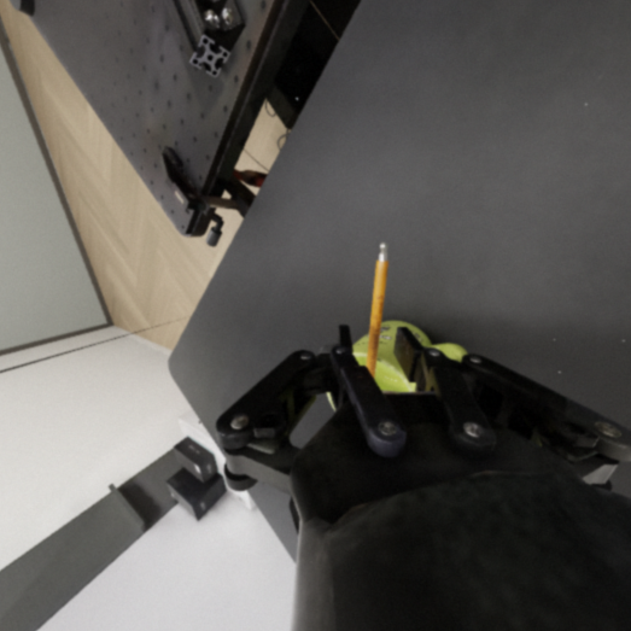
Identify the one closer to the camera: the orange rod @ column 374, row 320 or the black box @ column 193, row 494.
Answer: the orange rod
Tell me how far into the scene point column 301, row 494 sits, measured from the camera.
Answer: 0.058 meters
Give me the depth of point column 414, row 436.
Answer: 0.072 meters
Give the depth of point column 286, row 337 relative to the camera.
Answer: 0.375 meters
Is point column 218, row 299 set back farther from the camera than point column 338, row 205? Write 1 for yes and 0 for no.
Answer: 1
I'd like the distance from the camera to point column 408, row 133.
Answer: 0.215 meters
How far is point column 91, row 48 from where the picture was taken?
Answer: 0.393 meters
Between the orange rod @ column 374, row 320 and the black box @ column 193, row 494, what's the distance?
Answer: 1.205 meters
